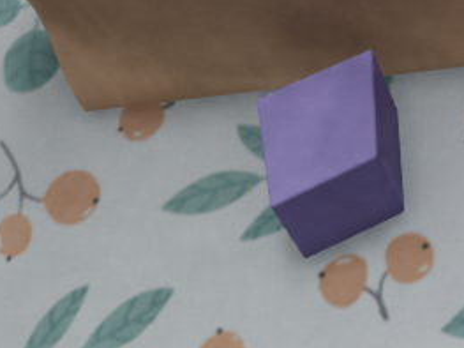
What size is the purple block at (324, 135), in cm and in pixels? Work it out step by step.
Physical size: about 6.8 cm
Opposite edges: (300, 79), (365, 229)
Size in pixels = sqrt((365 - 300)^2 + (229 - 79)^2) = 163 px
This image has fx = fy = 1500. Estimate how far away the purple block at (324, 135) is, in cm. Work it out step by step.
Distance from the camera = focal length * physical size / size in pixels = 1500 * 6.8 / 163 = 62.6 cm
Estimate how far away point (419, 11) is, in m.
0.620
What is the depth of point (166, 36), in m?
0.636
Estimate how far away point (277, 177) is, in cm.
59.6
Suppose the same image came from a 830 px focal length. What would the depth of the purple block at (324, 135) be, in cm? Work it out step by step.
Distance from the camera = focal length * physical size / size in pixels = 830 * 6.8 / 163 = 34.6 cm
